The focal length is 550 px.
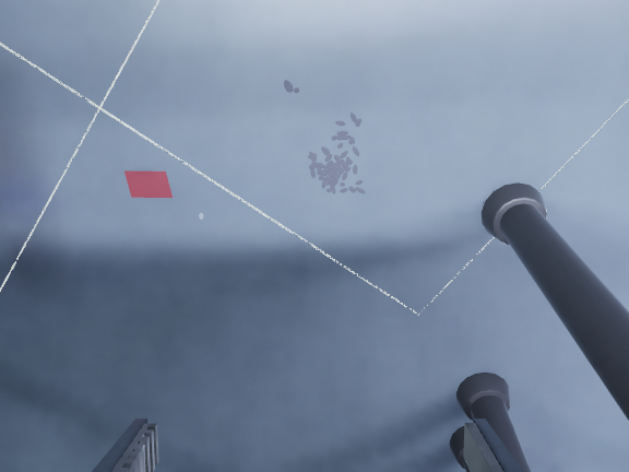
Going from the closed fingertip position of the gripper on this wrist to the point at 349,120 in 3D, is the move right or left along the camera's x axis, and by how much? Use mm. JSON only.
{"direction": "right", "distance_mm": 43}

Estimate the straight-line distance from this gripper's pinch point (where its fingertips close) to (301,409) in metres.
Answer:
0.72

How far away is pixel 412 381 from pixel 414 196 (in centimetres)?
30.1

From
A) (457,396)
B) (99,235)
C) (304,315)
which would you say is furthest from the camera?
(457,396)

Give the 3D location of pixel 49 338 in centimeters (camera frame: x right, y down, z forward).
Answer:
(-38.2, 14.7, 80.3)

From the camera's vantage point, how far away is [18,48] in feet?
2.04

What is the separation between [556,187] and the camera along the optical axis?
680 mm

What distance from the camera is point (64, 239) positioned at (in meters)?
0.73

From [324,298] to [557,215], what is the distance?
32.2cm

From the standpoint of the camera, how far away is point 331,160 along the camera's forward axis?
26.43 inches

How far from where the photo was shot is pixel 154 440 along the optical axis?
163 mm

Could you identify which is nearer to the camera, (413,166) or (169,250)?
(413,166)

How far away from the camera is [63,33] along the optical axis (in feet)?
2.01

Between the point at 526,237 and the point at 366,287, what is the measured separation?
0.24 m

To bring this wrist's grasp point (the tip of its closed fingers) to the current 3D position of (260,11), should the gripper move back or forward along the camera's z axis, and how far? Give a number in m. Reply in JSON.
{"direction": "forward", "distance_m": 0.432}

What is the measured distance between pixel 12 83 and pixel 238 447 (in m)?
0.62

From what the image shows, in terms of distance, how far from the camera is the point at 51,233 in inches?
28.57

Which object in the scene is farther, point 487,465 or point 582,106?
point 582,106

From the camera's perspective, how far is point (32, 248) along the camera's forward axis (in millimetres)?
737

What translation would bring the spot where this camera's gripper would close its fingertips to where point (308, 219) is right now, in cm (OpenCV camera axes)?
(-0.6, -8.3, 54.1)

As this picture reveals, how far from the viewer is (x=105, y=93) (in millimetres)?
642

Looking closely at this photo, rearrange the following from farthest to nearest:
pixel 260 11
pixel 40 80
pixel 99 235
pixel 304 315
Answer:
pixel 304 315 > pixel 99 235 > pixel 40 80 > pixel 260 11

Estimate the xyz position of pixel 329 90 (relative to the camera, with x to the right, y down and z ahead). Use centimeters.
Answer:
(1.7, -16.8, 63.4)

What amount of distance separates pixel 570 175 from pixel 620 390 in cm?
35.2

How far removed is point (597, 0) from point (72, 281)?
28.62 inches

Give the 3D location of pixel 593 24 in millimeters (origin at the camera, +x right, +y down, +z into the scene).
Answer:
(303, -230, 595)
